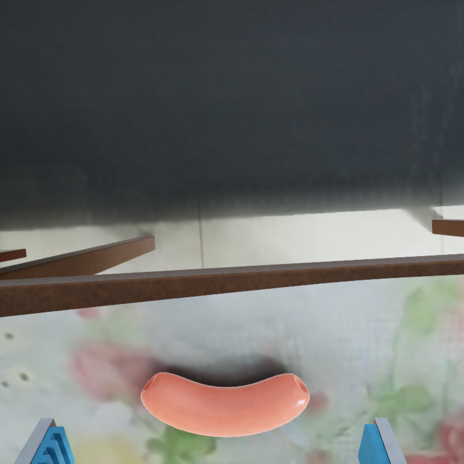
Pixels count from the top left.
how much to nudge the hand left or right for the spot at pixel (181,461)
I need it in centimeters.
Left by 2.1cm.

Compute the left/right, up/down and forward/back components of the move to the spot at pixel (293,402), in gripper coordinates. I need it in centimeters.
Right by 2.8cm, then down by 2.2cm, then forward by 3.0cm.

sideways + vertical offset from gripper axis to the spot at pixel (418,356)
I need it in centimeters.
Right by 8.6cm, then down by 1.9cm.

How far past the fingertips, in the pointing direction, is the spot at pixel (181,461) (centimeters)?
3.6cm.

